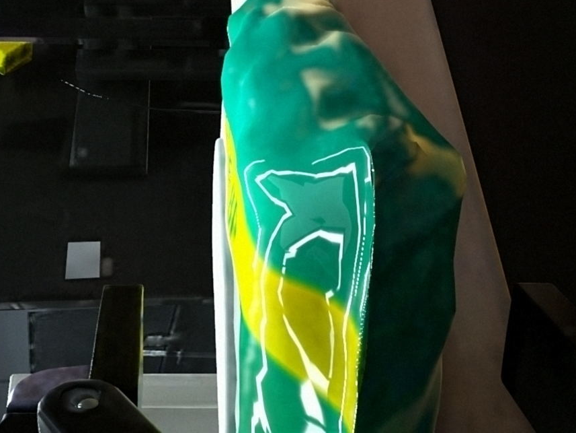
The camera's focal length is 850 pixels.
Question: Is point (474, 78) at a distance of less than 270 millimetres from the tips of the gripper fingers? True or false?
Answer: True

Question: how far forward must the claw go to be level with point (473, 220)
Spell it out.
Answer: Seventy-two millimetres

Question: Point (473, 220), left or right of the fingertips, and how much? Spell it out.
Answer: Right: fifty-six millimetres

